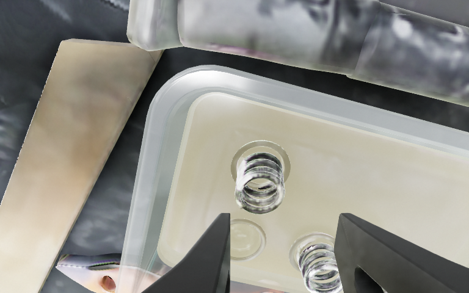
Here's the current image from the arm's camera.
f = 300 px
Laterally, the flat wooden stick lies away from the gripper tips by 9.0 centimetres left.
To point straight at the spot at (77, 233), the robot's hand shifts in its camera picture down.
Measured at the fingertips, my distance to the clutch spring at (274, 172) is 2.9 centimetres.
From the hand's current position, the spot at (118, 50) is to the left.
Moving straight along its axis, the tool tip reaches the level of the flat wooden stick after 4.1 centimetres.
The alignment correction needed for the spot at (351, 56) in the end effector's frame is 1.6 centimetres right and 4.8 centimetres up.
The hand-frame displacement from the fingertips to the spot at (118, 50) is 5.6 centimetres left, 4.6 centimetres up and 4.2 centimetres forward.
